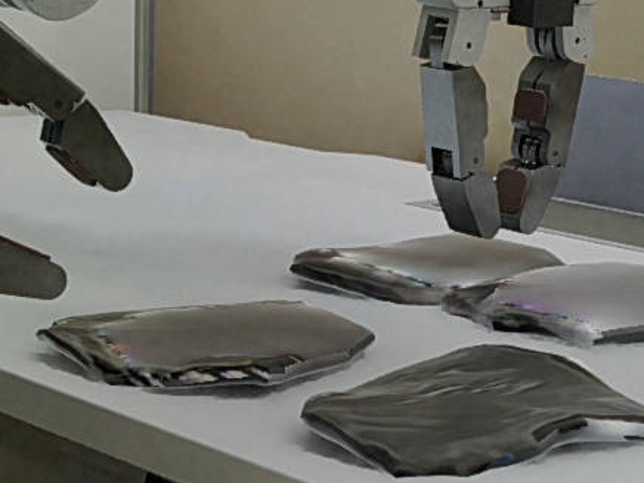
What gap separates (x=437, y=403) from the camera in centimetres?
108.4

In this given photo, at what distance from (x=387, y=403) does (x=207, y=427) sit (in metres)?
0.09

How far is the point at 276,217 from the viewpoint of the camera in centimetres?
174.7

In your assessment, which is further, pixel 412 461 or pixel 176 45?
pixel 176 45

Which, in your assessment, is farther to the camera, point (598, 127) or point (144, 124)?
point (144, 124)

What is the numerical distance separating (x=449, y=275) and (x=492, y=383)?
32.0 cm

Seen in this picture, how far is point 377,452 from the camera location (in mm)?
1018

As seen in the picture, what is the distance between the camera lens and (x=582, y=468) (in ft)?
3.38

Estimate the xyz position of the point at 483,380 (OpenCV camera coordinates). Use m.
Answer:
(0.087, 0.075, 1.129)

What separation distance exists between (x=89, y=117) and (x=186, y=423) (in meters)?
0.17

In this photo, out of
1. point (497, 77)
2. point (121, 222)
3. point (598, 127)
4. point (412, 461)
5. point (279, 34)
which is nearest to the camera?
point (412, 461)

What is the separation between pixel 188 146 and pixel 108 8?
34.8 cm

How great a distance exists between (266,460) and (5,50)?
0.26 meters

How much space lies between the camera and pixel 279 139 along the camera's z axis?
7.629 ft

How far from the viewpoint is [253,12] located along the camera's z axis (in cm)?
234.2

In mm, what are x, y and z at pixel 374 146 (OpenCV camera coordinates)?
(55, -99, 2204)

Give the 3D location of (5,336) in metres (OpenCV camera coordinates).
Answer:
(-0.194, 0.058, 1.282)

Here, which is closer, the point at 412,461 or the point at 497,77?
the point at 412,461

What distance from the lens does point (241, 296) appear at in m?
1.42

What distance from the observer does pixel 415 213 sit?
1.79 metres

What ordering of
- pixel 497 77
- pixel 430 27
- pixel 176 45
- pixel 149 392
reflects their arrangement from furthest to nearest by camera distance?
pixel 176 45 → pixel 497 77 → pixel 430 27 → pixel 149 392

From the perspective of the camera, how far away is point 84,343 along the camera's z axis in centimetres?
119.9

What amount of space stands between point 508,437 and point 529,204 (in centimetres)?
47.0
